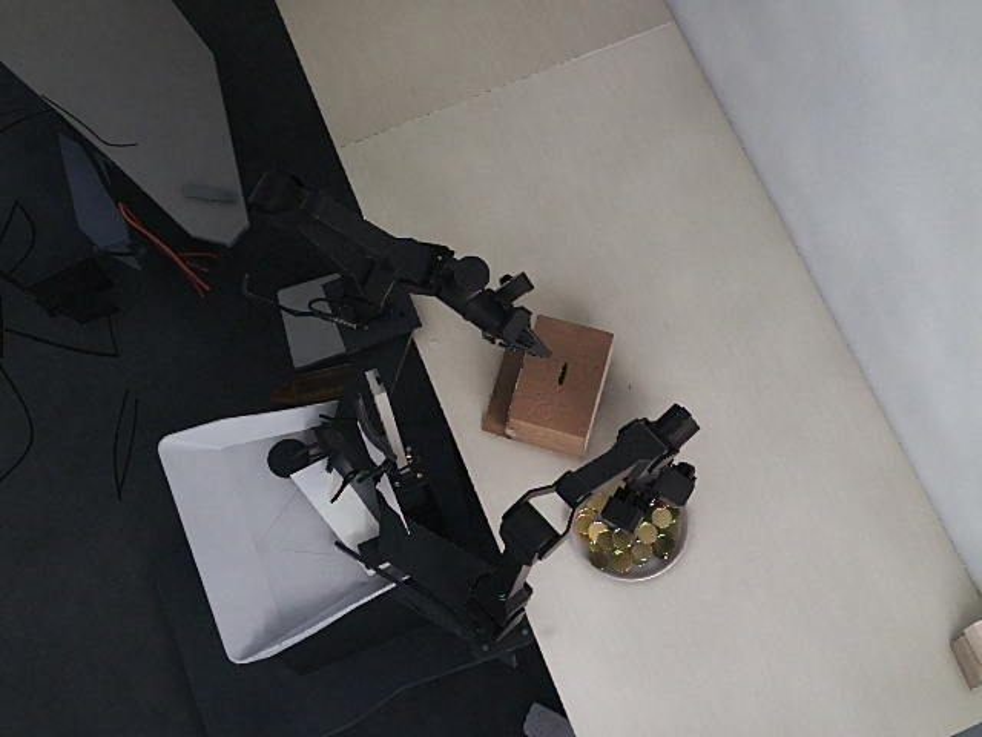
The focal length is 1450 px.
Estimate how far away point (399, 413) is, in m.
3.309
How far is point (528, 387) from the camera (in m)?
2.414
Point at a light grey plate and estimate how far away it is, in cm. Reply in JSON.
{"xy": [628, 575], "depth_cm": 239.8}
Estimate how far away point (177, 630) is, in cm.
309.5
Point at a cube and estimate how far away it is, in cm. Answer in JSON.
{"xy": [972, 667], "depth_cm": 226.7}
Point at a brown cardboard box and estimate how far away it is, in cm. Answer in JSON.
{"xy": [540, 401], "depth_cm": 240.5}
